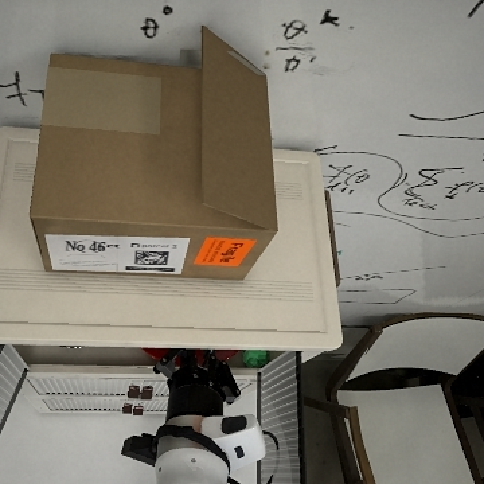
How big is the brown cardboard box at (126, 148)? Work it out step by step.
Real span ≈ 25.2 cm
Edges: (37, 144), (272, 155)
Span in the image = √((272 − 37)² + (155 − 144)²) = 235 px
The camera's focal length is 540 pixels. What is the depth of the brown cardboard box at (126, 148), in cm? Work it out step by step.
Distance = focal length × real span ÷ span in the image = 540 × 25.2 ÷ 235 = 57.9 cm
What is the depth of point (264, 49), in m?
0.629
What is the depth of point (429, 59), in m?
0.648
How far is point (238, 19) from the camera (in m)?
0.588
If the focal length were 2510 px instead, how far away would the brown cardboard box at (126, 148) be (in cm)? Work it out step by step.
Distance = focal length × real span ÷ span in the image = 2510 × 25.2 ÷ 235 = 269.2 cm
